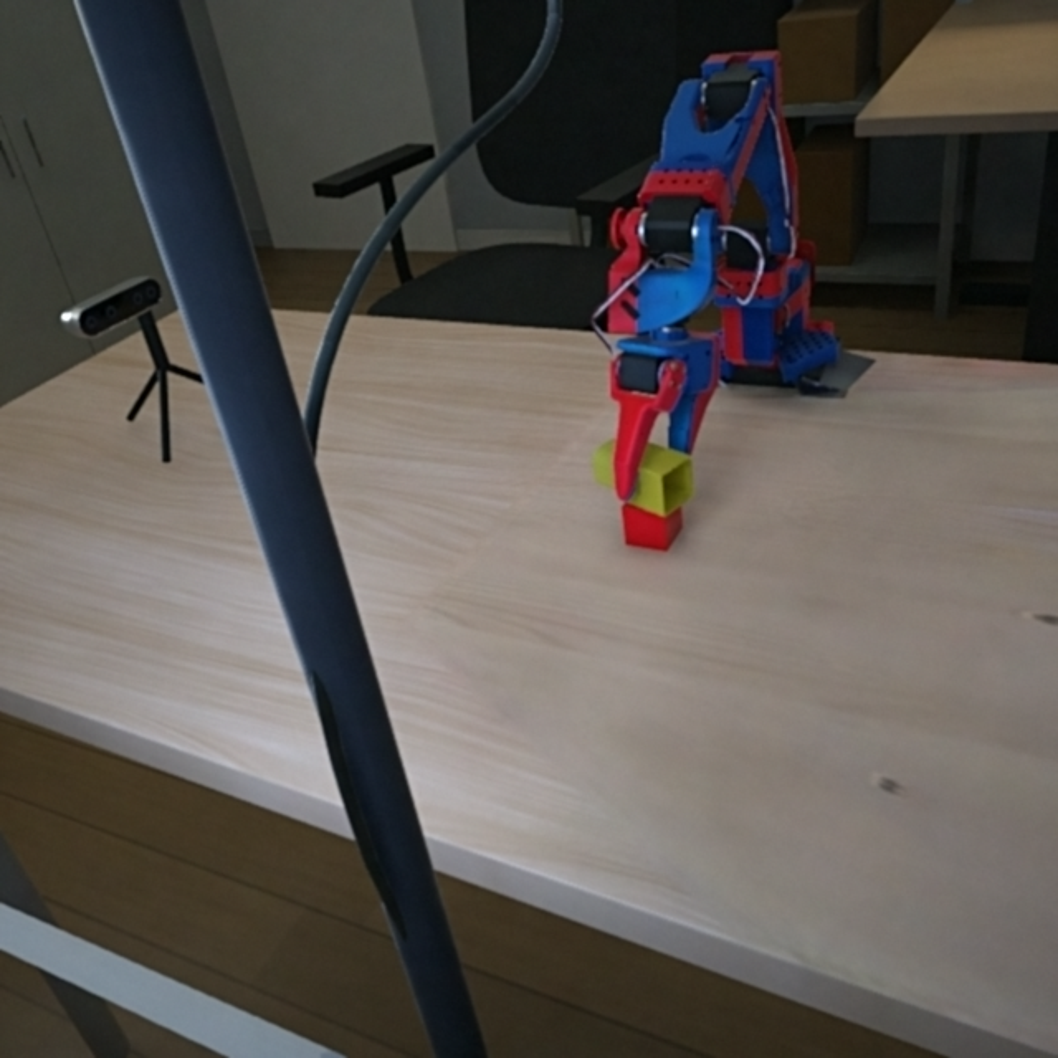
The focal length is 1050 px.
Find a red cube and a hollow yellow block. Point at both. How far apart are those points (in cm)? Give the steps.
Red cube: pixel (657, 534), depth ≈ 68.5 cm
Hollow yellow block: pixel (657, 478), depth ≈ 65.5 cm
Difference across the image ≈ 3.5 cm
Depth difference = 68.5 − 65.5 = 3.0 cm
Straight-line distance = √(difference across the image² + depth difference²) = √(3.5² + 3.0²) = 4.6 cm
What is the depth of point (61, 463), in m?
0.941
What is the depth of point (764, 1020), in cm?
118.6
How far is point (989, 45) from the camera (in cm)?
188.3
